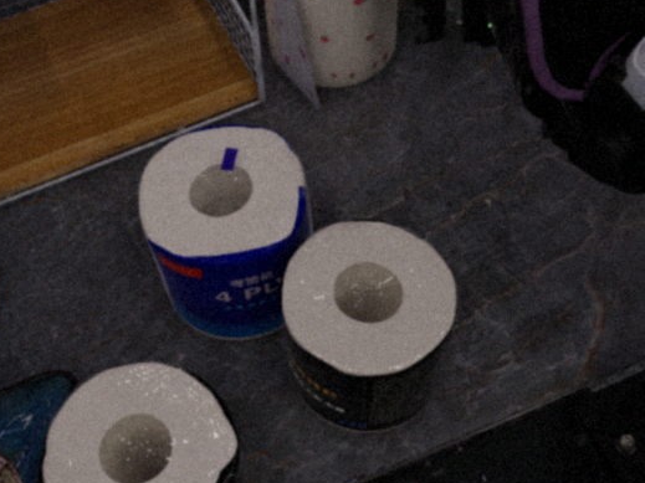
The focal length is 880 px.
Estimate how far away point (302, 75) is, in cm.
71.3
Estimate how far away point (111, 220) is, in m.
0.68
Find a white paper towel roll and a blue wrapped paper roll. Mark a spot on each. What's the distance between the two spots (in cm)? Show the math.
White paper towel roll: pixel (343, 42), depth ~ 69.2 cm
Blue wrapped paper roll: pixel (233, 184), depth ~ 55.4 cm
Difference in the image plane ~ 14.2 cm
Depth difference = 69.2 - 55.4 = 13.8 cm
Total distance = sqrt(difference in the image plane**2 + depth difference**2) = sqrt(14.2**2 + 13.8**2) = 19.8 cm
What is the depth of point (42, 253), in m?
0.67
